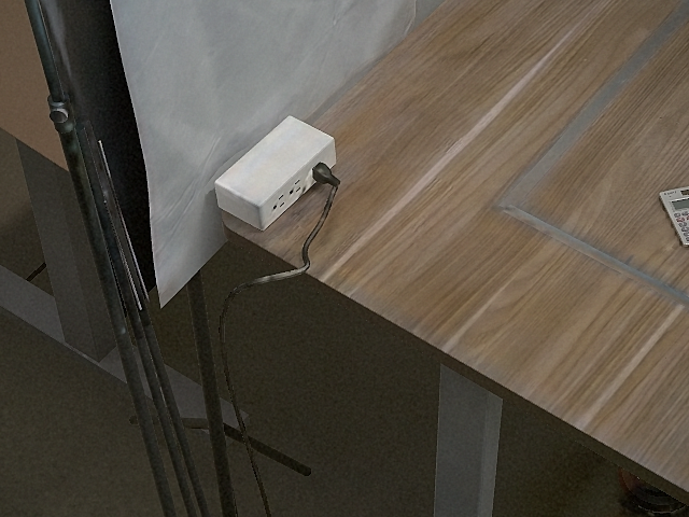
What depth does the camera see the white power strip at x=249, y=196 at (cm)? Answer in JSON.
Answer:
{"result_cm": 195}
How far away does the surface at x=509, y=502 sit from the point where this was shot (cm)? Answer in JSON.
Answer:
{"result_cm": 275}
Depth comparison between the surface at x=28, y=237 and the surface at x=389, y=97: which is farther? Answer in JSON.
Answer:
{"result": "surface at x=28, y=237"}
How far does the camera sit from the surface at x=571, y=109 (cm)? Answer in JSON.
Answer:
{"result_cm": 210}
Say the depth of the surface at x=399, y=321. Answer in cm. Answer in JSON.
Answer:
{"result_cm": 189}
